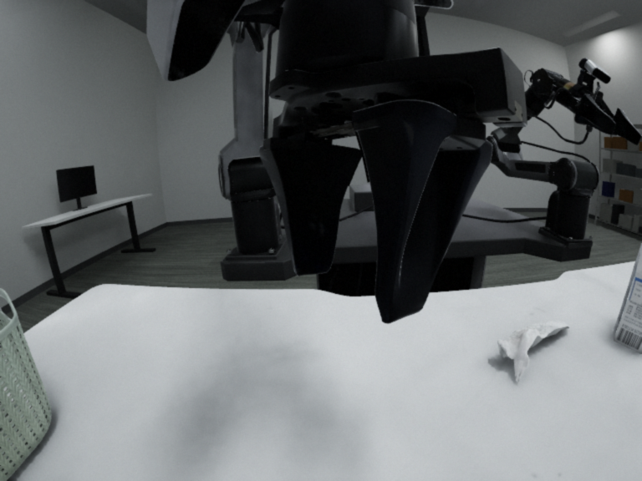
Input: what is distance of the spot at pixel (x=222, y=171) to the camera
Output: approx. 39.4 cm
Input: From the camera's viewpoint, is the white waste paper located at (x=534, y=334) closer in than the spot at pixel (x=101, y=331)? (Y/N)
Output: Y
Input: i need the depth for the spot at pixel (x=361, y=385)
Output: approx. 19.7 cm
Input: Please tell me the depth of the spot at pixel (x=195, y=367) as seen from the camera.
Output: approx. 21.8 cm
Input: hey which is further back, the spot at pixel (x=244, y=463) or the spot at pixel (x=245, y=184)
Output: the spot at pixel (x=245, y=184)
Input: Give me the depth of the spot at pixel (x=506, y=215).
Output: approx. 65.4 cm
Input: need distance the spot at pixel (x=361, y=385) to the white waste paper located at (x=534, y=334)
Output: approx. 14.8 cm
